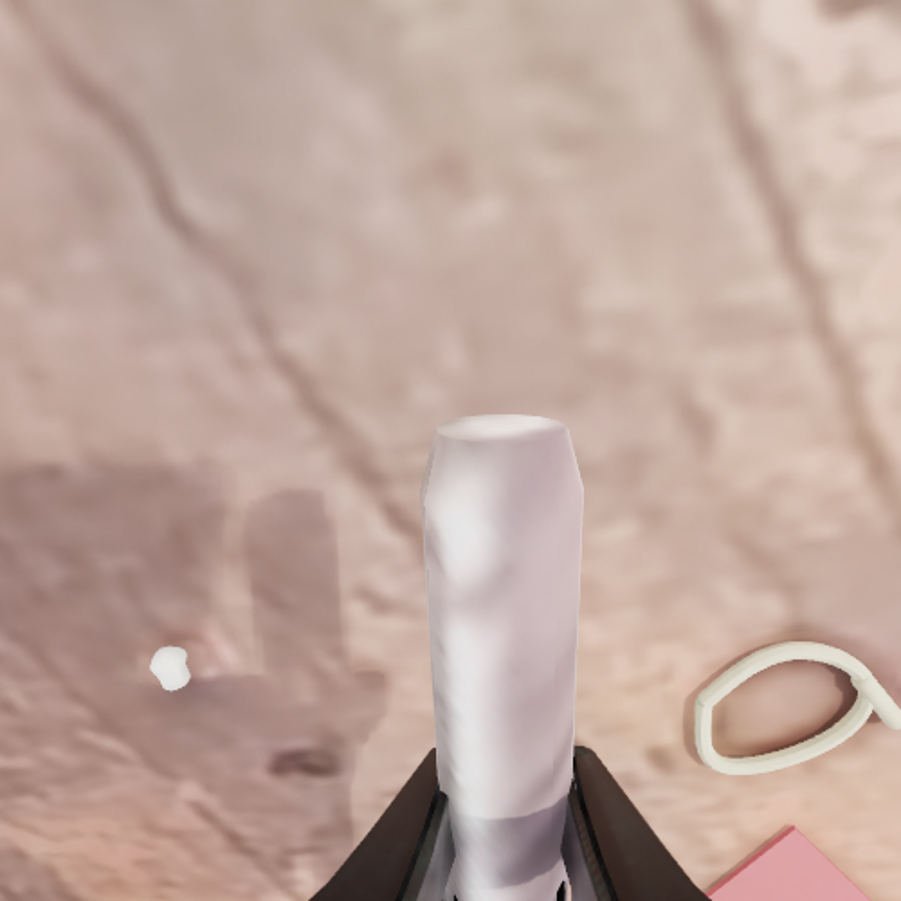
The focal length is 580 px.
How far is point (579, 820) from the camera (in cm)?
6.6
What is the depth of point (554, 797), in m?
0.071
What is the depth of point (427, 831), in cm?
6.3
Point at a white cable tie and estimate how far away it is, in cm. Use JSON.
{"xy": [763, 656], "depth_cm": 14.7}
